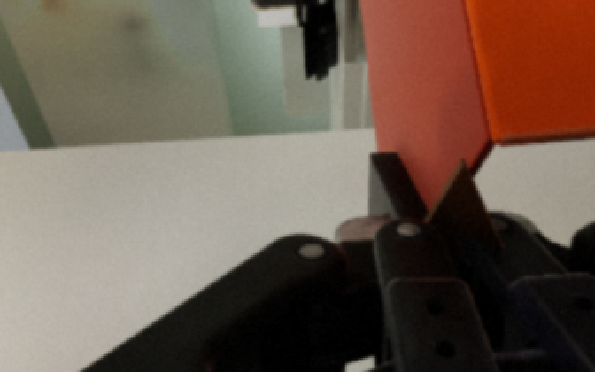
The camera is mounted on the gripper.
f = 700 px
Query: Tell me the distance from the viewpoint to pixel (x=353, y=264). Give it in inches.
Result: 5.1in or so.
Query: Depth comparison between pixel (x=411, y=245) and pixel (x=386, y=107): which is farther?
Result: I think pixel (x=386, y=107).
Query: Let me know the depth of pixel (x=316, y=248). Give it in inches.
Result: It's roughly 4.8in from the lens.
Query: Which sits in front relative to the camera, pixel (x=277, y=330) or pixel (x=569, y=27)?
Result: pixel (x=569, y=27)
